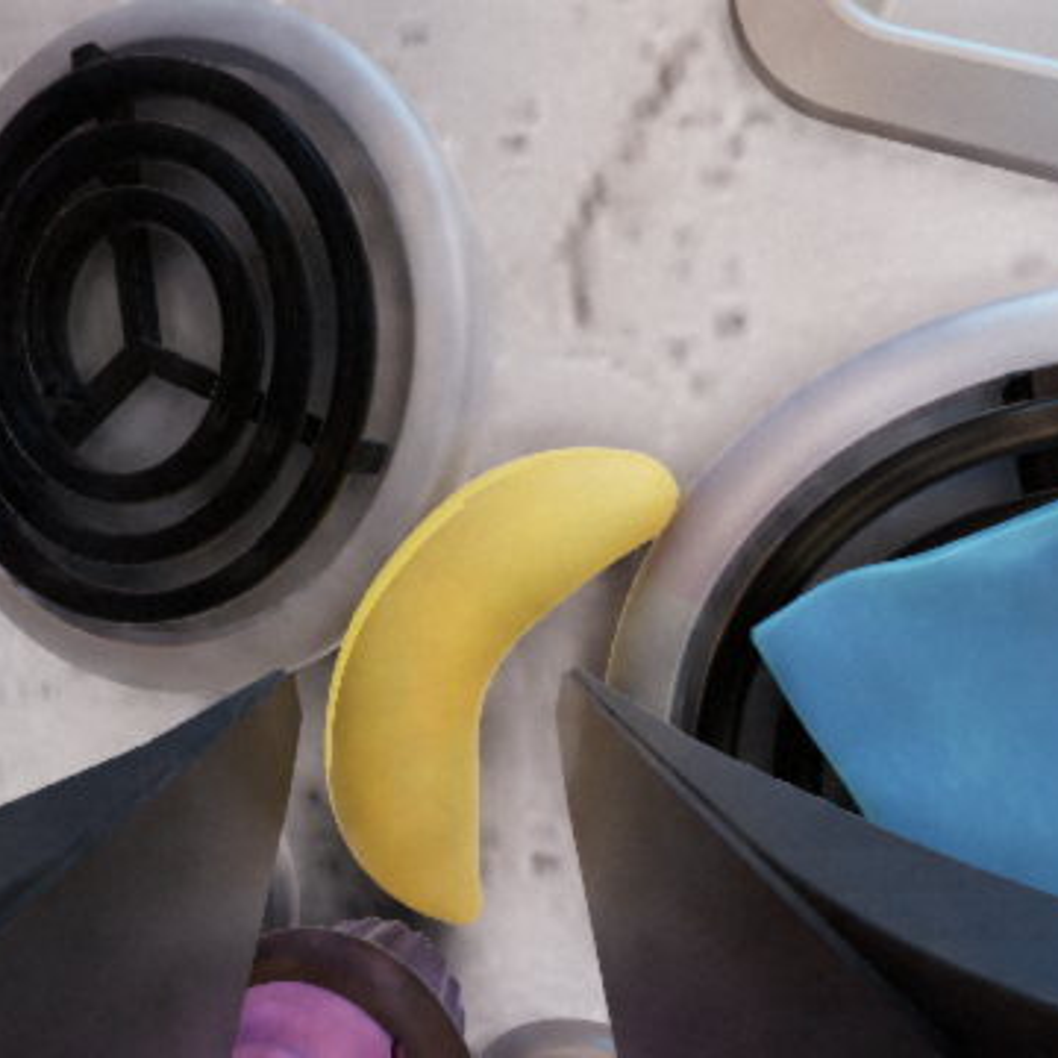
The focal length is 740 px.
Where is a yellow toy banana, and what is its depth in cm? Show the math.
Pixel: (407, 847)
Edge pixels: (364, 871), (568, 449)
Size in the image = sqrt((568 - 364)**2 + (871 - 449)**2) = 469 px
Real size ~ 7.4 cm
Depth = focal length * real size / size in the image = 740 * 7.4 / 469 = 11.7 cm
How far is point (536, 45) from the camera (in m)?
0.126
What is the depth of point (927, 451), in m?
0.094
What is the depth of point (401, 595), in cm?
11.2
